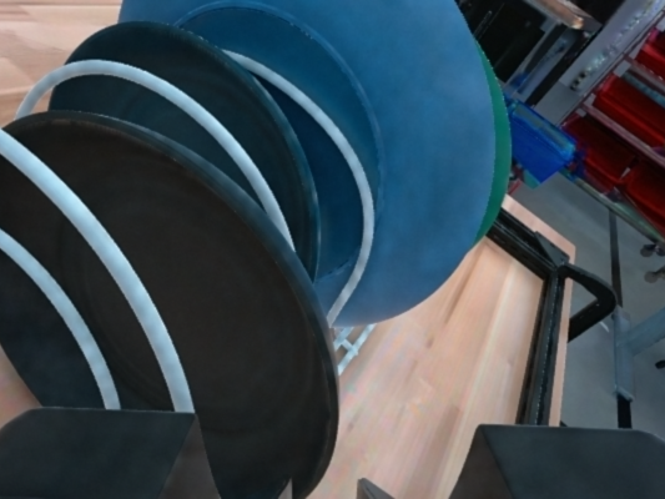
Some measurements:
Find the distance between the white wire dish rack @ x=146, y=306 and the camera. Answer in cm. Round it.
12 centimetres or so.
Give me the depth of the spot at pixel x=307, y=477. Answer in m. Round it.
It's about 0.19 metres away.
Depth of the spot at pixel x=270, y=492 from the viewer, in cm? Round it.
That's 11 centimetres.
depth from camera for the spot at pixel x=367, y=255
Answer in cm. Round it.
Somewhere near 25 centimetres.
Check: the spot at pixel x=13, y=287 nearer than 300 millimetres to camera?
yes
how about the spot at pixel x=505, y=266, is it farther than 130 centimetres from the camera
no
